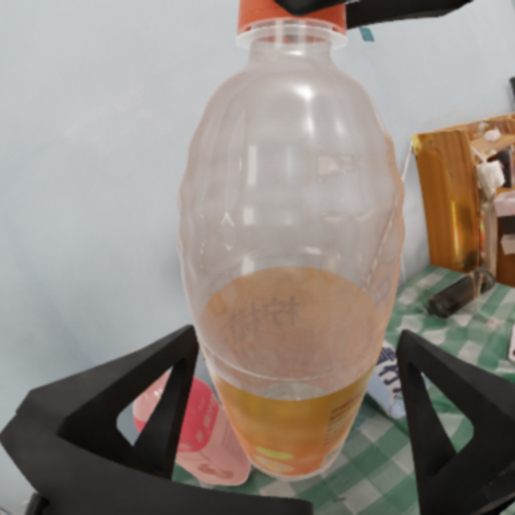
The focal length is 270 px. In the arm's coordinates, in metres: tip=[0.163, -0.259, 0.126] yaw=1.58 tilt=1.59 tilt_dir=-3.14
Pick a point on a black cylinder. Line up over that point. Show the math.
Black cylinder: at (451, 306)
Going straight down, the gripper lands at: (341, 444)
Error right in the picture ≈ 0.188 m
Error up in the picture ≈ 0.238 m
Picture right, in the arm's axes = (cos(yaw), sin(yaw)) = (cos(1.58), sin(1.58)) = (-0.009, 1.000)
Picture up, in the arm's axes = (-sin(yaw), cos(yaw)) = (-1.000, -0.009)
Move = error right · picture right + error up · picture up = 0.188 · (-0.009, 1.000) + 0.238 · (-1.000, -0.009) = (-0.240, 0.186) m
Goal = tip + move = (0.163, -0.259) + (-0.240, 0.186) = (-0.077, -0.073) m
Distance to move = √((-0.240)² + 0.186²) = 0.304 m
Lined up already (within 0.02 m)? 0.304 ≥ 0.02, so no
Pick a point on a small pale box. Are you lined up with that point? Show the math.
Small pale box: at (507, 207)
Going straight down, the gripper lands at: (341, 444)
Error right in the picture ≈ 0.333 m
Error up in the picture ≈ 0.279 m
Picture right, in the arm's axes = (cos(yaw), sin(yaw)) = (cos(1.58), sin(1.58)) = (-0.009, 1.000)
Picture up, in the arm's axes = (-sin(yaw), cos(yaw)) = (-1.000, -0.009)
Move = error right · picture right + error up · picture up = 0.333 · (-0.009, 1.000) + 0.279 · (-1.000, -0.009) = (-0.282, 0.330) m
Goal = tip + move = (0.163, -0.259) + (-0.282, 0.330) = (-0.119, 0.071) m
Distance to move = √((-0.282)² + 0.330²) = 0.434 m
Lined up (within 0.02 m)? 0.434 ≥ 0.02, so no
